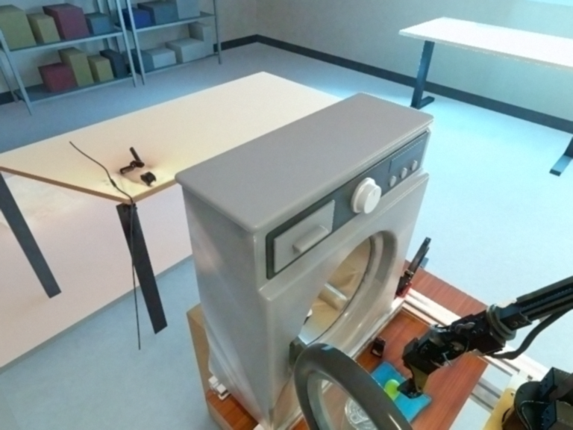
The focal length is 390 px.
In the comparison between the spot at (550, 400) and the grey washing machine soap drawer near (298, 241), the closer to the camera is the grey washing machine soap drawer near (298, 241).
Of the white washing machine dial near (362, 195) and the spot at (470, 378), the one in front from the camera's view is the white washing machine dial near (362, 195).
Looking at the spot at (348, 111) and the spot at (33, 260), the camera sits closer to the spot at (348, 111).
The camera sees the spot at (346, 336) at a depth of 74.9 cm.
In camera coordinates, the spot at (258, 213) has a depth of 40.0 cm.
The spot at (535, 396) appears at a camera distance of 60.6 cm.
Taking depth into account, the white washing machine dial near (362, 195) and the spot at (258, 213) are 16.5 cm apart.
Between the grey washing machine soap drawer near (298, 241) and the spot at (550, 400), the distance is 46.3 cm.
